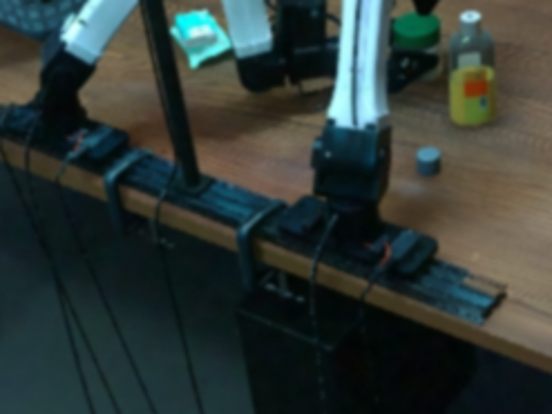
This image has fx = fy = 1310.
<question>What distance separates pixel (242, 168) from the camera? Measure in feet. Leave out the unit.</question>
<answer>5.9</answer>
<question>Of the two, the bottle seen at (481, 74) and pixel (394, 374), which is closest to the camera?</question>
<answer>bottle seen at (481, 74)</answer>
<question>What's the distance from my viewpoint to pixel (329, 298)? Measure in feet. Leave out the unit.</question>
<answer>6.7</answer>
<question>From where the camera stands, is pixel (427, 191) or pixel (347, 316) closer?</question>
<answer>pixel (427, 191)</answer>
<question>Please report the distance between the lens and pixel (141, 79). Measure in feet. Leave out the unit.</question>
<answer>6.6</answer>
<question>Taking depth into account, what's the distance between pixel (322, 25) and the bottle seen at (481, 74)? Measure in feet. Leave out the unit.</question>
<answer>0.8</answer>
